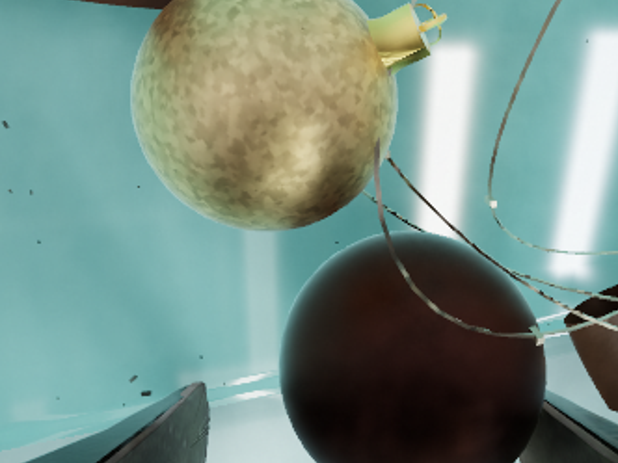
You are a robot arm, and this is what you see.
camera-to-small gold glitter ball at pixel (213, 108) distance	2.8 inches
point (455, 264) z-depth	3.9 inches
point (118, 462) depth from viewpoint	3.5 inches
